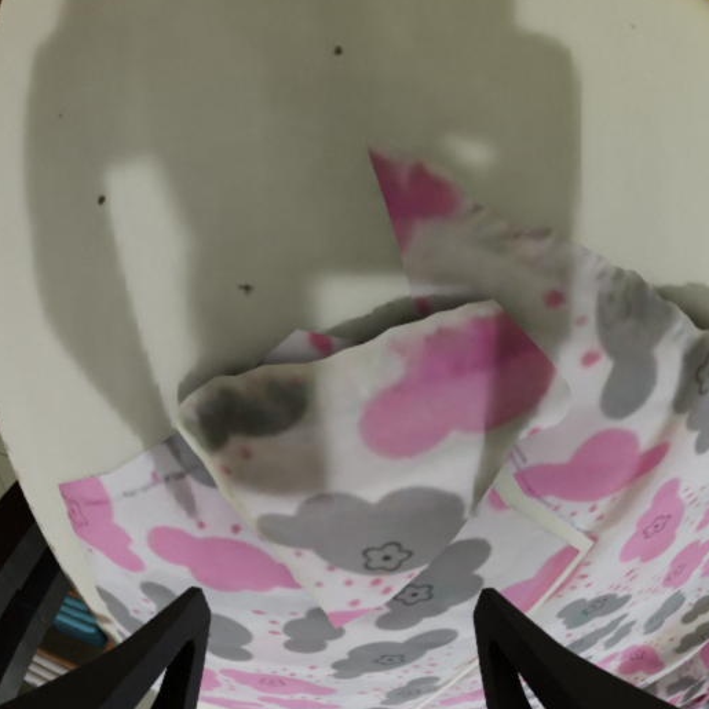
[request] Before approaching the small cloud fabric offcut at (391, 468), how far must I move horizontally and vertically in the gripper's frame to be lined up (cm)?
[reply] Right by 1.2 centimetres and up by 4.1 centimetres.
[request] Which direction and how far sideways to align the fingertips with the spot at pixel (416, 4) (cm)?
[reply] Right by 1.6 centimetres.
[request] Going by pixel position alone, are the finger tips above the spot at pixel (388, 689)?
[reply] Yes.
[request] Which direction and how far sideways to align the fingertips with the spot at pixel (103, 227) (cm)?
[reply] Left by 5.4 centimetres.
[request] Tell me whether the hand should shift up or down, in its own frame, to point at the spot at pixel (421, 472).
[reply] Up.
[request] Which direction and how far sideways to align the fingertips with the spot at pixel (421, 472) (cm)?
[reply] Right by 2.0 centimetres.
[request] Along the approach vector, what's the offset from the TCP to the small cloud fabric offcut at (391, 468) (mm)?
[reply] 12 millimetres.
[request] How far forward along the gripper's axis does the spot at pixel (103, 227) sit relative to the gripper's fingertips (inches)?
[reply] 0.5 inches.
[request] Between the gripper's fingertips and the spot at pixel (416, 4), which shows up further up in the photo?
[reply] The spot at pixel (416, 4).
